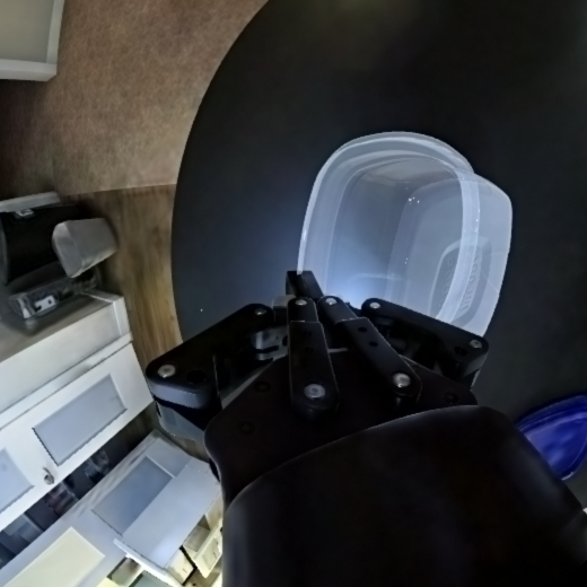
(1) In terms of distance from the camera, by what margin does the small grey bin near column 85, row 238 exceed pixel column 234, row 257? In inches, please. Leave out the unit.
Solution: 34.5
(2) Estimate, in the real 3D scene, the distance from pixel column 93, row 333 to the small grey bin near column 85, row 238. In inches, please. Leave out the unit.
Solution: 20.6
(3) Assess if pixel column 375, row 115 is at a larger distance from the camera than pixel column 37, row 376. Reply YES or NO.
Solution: NO
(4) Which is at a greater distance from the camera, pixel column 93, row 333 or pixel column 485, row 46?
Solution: pixel column 93, row 333
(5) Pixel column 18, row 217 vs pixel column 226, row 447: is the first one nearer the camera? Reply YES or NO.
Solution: NO
